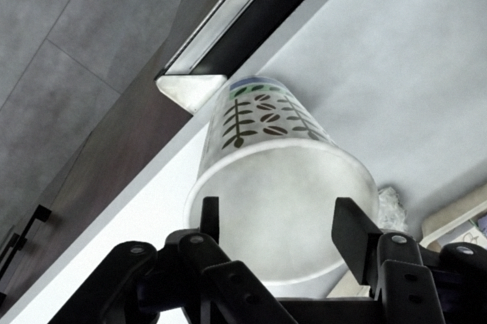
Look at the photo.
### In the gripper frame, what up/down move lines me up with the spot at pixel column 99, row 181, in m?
Down by 0.106 m.

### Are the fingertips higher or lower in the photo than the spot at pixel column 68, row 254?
Higher.

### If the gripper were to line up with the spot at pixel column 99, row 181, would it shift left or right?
Left.

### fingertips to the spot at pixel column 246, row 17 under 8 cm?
No.

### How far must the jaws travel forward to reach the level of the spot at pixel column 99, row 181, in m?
0.331 m.

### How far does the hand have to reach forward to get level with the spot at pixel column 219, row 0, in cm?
14.1 cm.

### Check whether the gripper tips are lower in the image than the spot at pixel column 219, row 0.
Yes.

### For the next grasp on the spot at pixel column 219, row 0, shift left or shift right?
Left.

